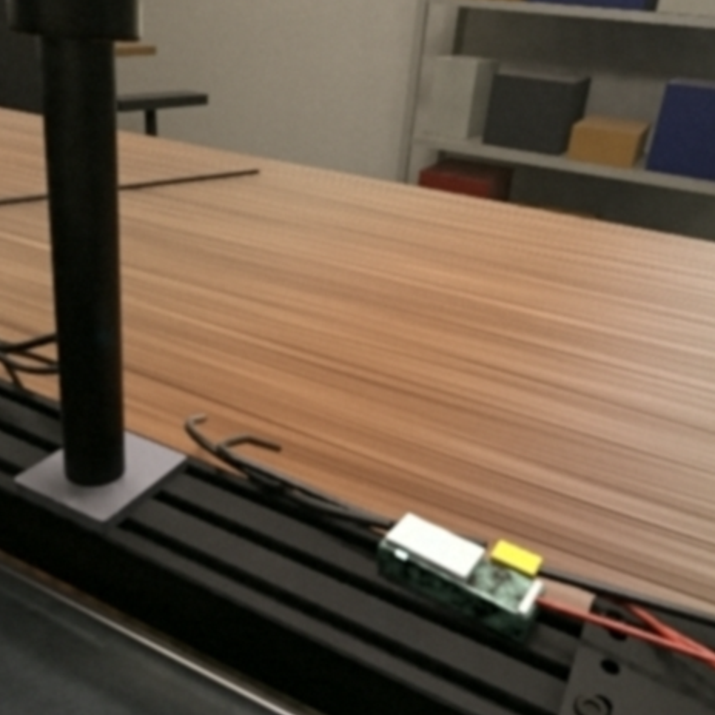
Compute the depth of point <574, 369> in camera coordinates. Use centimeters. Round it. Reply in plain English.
Looks like 52 cm.
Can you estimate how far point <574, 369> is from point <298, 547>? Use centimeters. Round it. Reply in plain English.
Roughly 30 cm.
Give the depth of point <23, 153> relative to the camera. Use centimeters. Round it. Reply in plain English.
Depth: 94 cm.
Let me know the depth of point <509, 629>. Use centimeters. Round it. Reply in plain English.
25 cm from the camera.
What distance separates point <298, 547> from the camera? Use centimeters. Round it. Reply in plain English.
It's roughly 27 cm from the lens.
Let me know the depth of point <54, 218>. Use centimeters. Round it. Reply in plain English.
About 24 cm.
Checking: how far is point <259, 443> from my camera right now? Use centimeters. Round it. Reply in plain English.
About 34 cm.
